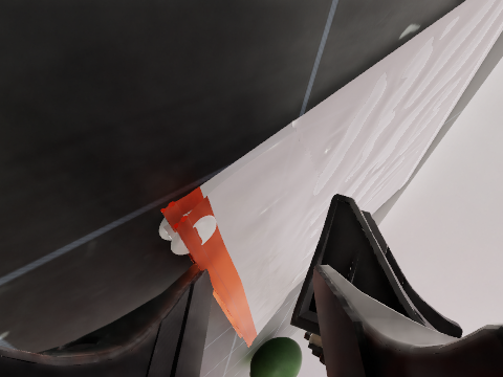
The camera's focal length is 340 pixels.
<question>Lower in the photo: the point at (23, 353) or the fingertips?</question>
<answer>In the photo, the point at (23, 353) appears lower than the fingertips.</answer>
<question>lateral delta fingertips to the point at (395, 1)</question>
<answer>Roughly 48 mm right for the point at (395, 1).</answer>
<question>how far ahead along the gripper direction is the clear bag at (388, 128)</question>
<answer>92 mm forward.</answer>
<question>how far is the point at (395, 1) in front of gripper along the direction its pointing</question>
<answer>About 50 mm, forward only.</answer>
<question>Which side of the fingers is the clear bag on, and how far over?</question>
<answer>It comes to 74 mm right.</answer>
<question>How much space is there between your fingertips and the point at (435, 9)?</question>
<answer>Around 130 mm, I'd say.</answer>
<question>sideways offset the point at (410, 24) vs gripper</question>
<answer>About 61 mm right, I think.</answer>
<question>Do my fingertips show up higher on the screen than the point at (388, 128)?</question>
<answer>No.</answer>
